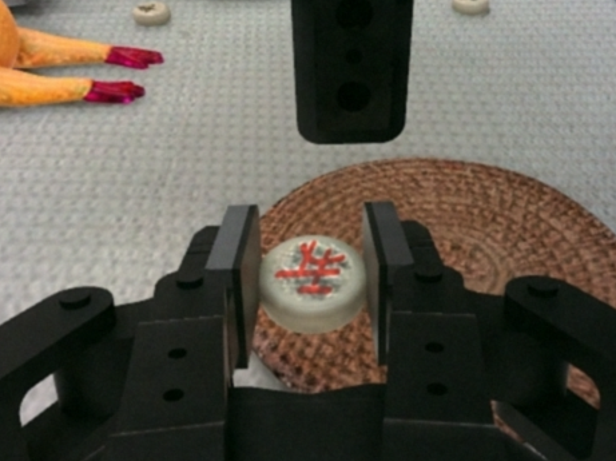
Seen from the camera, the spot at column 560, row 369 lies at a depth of 11.1 centimetres.
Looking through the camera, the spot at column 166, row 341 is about 9.1 centimetres away.
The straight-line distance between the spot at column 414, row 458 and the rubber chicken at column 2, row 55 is 38.8 centimetres.
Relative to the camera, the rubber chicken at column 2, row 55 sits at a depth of 38.5 centimetres.
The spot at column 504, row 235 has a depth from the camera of 27.8 centimetres.
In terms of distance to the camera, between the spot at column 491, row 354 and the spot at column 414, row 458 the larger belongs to the spot at column 491, row 354.
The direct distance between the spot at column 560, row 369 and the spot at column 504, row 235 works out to 17.3 centimetres.
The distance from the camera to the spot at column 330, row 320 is 15.1 centimetres.
